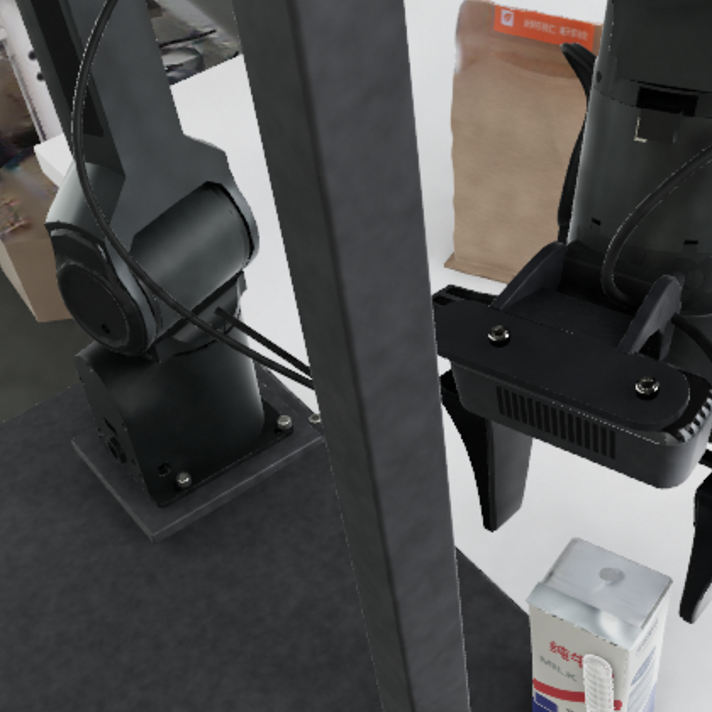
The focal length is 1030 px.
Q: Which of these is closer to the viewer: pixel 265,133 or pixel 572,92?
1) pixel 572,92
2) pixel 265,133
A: 2)
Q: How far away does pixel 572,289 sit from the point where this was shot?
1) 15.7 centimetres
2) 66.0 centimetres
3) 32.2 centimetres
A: 3)
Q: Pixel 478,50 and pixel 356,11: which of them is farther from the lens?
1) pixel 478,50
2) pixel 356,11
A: 1)
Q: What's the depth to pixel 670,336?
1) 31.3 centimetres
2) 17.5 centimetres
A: 1)
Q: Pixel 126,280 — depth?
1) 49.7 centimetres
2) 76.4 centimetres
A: 1)
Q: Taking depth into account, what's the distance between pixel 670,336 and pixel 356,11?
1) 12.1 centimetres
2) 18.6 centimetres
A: 2)
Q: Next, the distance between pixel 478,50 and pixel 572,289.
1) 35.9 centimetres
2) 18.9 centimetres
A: 1)
